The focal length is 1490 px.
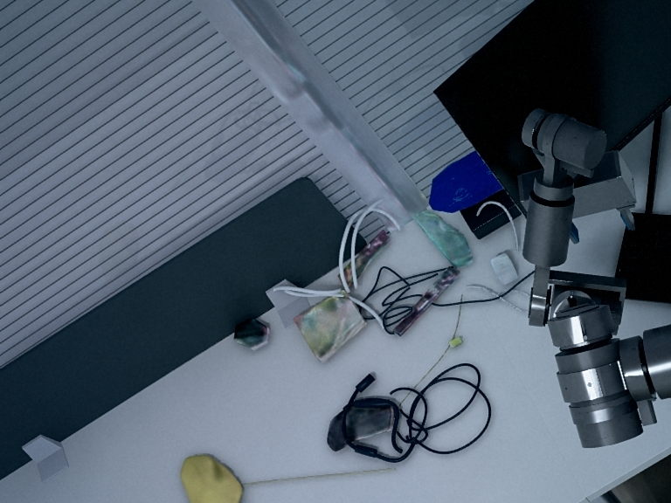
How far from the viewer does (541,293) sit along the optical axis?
6.574ft

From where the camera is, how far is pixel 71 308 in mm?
2351

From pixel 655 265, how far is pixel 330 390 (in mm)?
553

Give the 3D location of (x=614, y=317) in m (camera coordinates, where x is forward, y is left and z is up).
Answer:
(1.981, -0.372, -0.088)

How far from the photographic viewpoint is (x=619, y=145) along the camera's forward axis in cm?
223.7

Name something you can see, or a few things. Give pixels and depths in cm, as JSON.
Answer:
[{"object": "green wrapper", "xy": [453, 247], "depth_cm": 240.3}, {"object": "mottled rectangular box", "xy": [332, 328], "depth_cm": 241.0}, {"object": "black tangled cable", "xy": [358, 448], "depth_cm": 229.8}]

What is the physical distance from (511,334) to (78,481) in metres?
0.790

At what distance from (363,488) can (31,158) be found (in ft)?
2.329

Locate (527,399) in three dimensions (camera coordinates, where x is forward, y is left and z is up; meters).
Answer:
(2.236, -0.288, -0.223)

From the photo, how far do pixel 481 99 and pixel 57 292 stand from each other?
2.440 ft

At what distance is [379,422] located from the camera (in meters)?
2.306

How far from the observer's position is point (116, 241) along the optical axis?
2.276 metres

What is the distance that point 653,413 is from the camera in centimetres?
171.7

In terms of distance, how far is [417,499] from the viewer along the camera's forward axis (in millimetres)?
2238

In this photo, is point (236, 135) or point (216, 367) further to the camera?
point (216, 367)

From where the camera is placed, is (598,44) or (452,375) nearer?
(598,44)

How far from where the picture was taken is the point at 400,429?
2.305m
